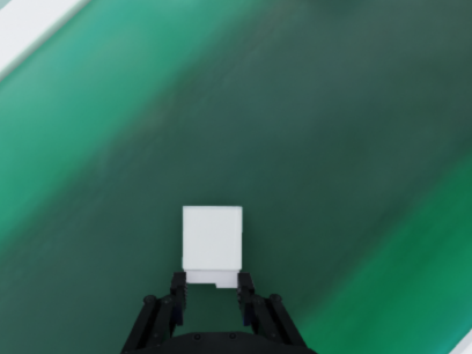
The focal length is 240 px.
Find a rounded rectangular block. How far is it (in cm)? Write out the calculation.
Position in the image: (220, 248)
Edges: (212, 206), (212, 269)
Apparent size = 269 - 206 = 63 px
Actual size ≈ 4.2 cm
Depth = focal length × actual size / apparent size = 240 × 4.2 / 63 = 16.0 cm
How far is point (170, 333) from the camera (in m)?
0.14
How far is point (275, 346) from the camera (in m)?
0.11
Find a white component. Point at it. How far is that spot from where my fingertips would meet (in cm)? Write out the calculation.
Where the fingertips would meet: pixel (211, 279), depth ≈ 16.9 cm
White component: pixel (225, 281), depth ≈ 16.2 cm
Forward = object depth - fingertip depth = 16.2 - 16.9 = -0.7 cm
Right of the fingertips ≈ 0.9 cm
Down from the fingertips ≈ 0.0 cm
Total distance = √(forward² + right² + down²) = √((-0.7)² + 0.9² + 0.0²) = 1.1 cm
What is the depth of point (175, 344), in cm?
10.9
